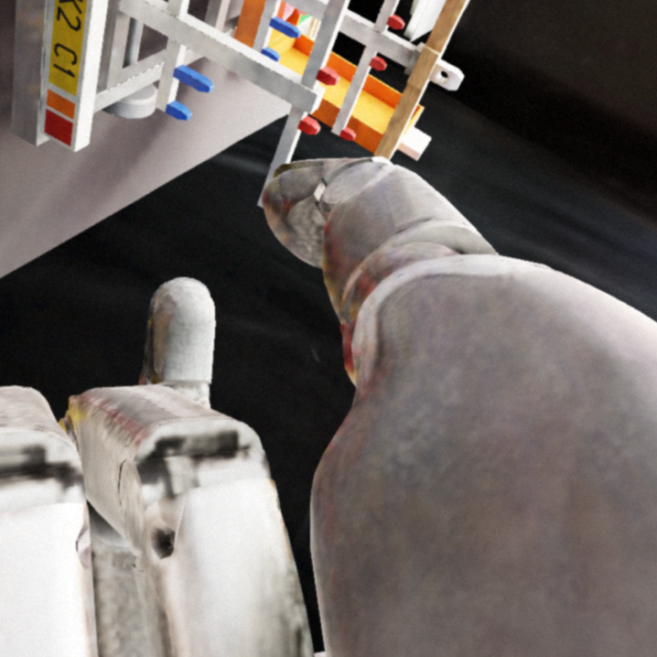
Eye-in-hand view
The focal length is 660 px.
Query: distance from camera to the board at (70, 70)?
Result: 31.7 cm.
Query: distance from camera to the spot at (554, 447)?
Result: 4.7 cm.
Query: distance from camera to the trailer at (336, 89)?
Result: 58.1 cm.
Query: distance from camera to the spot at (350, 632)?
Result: 4.7 cm.
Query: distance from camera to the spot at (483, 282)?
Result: 6.8 cm.
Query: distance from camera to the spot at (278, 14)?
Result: 56.2 cm.
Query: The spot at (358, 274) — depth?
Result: 8.6 cm.
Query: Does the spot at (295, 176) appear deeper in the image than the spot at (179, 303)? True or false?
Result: False.
